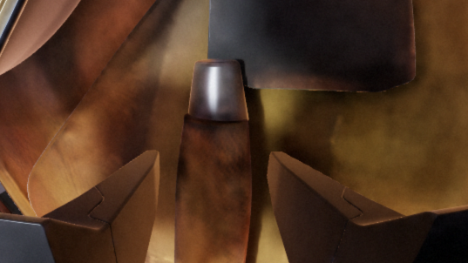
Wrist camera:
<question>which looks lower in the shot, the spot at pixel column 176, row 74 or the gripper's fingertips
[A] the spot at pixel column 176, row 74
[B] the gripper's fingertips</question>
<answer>B</answer>
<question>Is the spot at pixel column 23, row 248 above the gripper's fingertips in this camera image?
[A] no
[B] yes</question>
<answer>A</answer>
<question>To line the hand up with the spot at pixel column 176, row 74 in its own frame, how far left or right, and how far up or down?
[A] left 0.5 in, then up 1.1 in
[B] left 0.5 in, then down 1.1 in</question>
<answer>A</answer>
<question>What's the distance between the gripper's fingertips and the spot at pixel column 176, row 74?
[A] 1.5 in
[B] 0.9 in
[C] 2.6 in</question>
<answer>A</answer>
